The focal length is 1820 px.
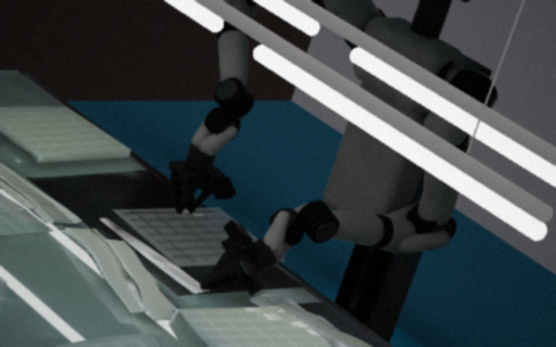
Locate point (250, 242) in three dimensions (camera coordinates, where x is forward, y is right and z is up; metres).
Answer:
(3.338, -0.051, -0.126)

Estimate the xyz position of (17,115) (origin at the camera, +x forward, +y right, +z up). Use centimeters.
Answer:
(388.2, -55.5, 12.4)

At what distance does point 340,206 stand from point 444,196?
0.846 ft

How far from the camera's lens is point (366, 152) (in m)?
3.619

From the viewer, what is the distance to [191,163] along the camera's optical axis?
3.624 metres

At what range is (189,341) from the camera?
10.301ft

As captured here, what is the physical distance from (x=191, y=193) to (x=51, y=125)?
42.9cm

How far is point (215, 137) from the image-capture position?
3608 millimetres

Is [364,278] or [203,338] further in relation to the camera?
[364,278]

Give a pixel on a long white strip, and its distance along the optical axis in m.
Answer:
[188, 280], 3.411 m

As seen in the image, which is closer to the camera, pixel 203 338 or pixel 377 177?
pixel 203 338

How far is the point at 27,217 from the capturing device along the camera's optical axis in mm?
3454

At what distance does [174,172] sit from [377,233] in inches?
17.50

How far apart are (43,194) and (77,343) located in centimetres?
58.8

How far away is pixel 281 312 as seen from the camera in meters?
3.315

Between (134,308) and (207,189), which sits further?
(207,189)

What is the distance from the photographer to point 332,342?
3327 millimetres

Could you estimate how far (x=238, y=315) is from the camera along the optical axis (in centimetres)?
324.8
